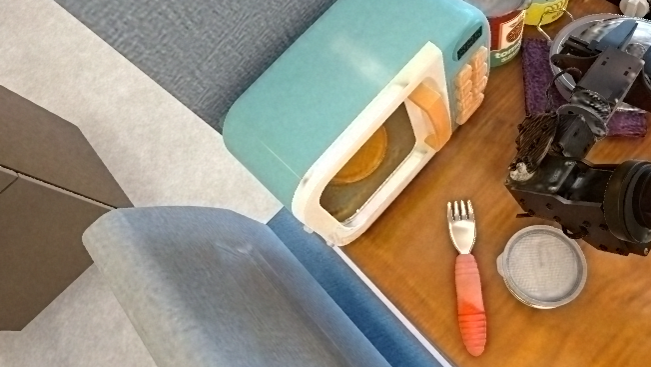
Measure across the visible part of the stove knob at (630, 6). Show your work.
Real size ≈ 2.8 cm
Edges: (619, 6), (648, 6)
Apparent size = 648 - 619 = 29 px
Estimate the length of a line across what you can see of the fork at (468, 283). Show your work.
Real size ≈ 11.5 cm
Edges: (461, 220), (476, 355)
Apparent size = sqrt((476 - 461)^2 + (355 - 220)^2) = 136 px
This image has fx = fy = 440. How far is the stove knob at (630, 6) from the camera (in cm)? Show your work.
Depth = focal length * real size / apparent size = 440 * 2.8 / 29 = 42.5 cm
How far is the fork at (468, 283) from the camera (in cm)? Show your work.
Depth = focal length * real size / apparent size = 440 * 11.5 / 136 = 37.2 cm
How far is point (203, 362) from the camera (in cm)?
30.4
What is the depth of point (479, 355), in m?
0.370
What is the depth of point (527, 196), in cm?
29.7
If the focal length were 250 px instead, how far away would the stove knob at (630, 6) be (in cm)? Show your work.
Depth = focal length * real size / apparent size = 250 * 2.8 / 29 = 24.1 cm
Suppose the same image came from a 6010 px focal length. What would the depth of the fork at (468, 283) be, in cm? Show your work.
Depth = focal length * real size / apparent size = 6010 * 11.5 / 136 = 508.2 cm
